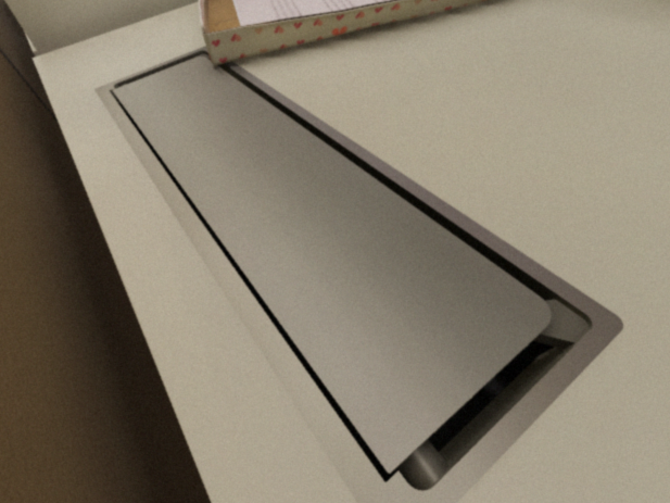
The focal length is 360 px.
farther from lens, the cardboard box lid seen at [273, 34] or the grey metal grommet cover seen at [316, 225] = cardboard box lid
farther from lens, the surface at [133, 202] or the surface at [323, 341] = surface at [133, 202]
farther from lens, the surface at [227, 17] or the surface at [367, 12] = surface at [227, 17]
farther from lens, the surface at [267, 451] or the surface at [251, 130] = surface at [251, 130]
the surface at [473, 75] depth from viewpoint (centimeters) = 31.9
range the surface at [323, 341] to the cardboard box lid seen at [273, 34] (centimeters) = 35.0
